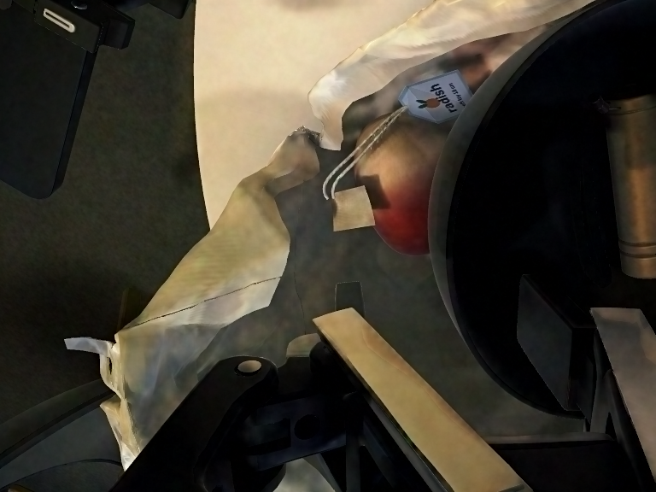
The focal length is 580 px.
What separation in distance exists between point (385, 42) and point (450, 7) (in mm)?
29

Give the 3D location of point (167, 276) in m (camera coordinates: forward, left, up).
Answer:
(1.532, 0.421, -0.080)

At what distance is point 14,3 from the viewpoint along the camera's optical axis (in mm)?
366

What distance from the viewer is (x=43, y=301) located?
174.2 cm

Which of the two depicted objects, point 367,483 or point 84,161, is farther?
point 84,161

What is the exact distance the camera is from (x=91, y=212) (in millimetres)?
1474

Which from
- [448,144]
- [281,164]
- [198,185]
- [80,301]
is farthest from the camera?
[80,301]

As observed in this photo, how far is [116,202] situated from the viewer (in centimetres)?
143.3

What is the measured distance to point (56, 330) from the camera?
71.19 inches

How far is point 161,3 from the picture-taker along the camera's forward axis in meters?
0.374

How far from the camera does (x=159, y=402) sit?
0.214 metres

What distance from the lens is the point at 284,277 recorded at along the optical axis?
0.326 meters

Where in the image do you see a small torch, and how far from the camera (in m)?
(638,248), 0.271 m

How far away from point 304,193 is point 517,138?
0.108 metres

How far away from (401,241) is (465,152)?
0.090 m

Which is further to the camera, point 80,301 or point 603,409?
point 80,301

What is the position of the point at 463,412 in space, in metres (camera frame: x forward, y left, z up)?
(0.412, -0.096, -0.117)

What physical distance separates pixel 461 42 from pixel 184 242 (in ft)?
4.242
